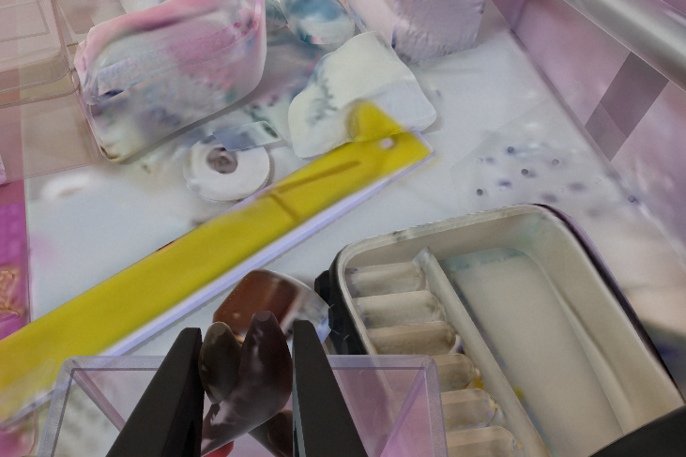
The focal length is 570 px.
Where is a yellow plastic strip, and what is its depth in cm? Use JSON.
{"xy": [83, 321], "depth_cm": 22.1}
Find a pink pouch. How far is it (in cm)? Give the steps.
Position in the image: (224, 59)
Opposite edges: (82, 103), (265, 30)
Apparent size = √((265 - 82)² + (103 - 30)²) = 197 px
Actual size ≈ 9.6 cm
Depth = focal length × actual size / apparent size = 570 × 9.6 / 197 = 27.8 cm
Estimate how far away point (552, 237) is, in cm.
23.3
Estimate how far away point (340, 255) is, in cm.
20.9
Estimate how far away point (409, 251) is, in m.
0.22
